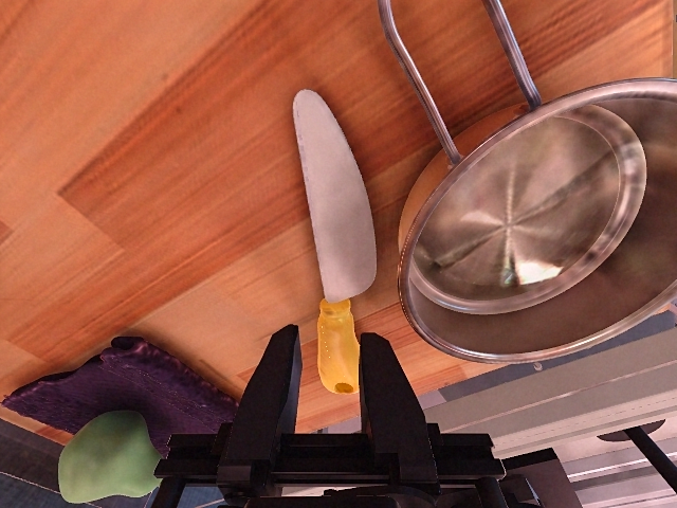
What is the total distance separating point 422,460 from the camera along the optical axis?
0.070m

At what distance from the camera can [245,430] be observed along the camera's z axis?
0.251ft

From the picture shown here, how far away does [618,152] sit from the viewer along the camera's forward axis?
0.092 m

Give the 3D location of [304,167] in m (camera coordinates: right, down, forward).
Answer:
(-0.012, -0.030, 0.093)

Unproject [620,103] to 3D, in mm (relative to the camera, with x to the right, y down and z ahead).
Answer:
(76, -41, 72)

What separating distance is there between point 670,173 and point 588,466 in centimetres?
40.0

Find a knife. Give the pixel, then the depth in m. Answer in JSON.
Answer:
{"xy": [342, 225], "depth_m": 0.102}

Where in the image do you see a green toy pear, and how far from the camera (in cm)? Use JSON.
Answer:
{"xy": [107, 457], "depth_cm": 13.3}

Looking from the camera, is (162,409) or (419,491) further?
(162,409)

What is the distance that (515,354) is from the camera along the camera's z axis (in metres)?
0.108

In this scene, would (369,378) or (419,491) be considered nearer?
(419,491)

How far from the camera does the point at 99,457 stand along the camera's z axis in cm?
13.2

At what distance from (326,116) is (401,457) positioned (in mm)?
101

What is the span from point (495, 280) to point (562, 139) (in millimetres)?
59

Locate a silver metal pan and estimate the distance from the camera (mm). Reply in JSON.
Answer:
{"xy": [502, 210], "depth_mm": 103}

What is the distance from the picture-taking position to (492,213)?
0.342 ft

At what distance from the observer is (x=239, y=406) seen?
0.268 ft

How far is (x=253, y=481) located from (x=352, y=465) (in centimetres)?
2.7

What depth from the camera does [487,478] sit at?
0.075 meters

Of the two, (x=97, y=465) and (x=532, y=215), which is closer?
(x=532, y=215)
